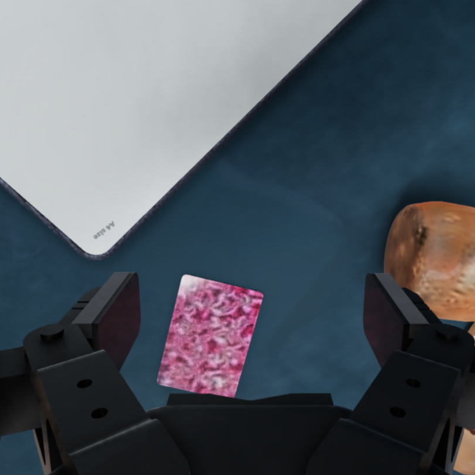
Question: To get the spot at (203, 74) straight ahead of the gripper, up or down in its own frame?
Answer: up

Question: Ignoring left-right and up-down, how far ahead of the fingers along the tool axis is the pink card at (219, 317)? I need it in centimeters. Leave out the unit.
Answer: 13.3

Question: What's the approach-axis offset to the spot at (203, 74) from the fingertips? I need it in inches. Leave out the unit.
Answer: 5.1

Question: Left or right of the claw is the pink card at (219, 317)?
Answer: left

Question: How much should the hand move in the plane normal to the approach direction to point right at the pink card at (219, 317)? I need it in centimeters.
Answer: 2.4 to the left; 7.7 down

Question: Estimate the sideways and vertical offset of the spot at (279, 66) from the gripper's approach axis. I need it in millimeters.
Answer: 15 to the right; 85 up

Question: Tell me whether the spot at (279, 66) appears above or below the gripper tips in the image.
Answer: above

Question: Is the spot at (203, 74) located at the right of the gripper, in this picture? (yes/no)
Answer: no

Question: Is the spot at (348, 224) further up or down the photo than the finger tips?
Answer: up

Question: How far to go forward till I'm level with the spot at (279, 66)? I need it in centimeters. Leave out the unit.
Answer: 12.9

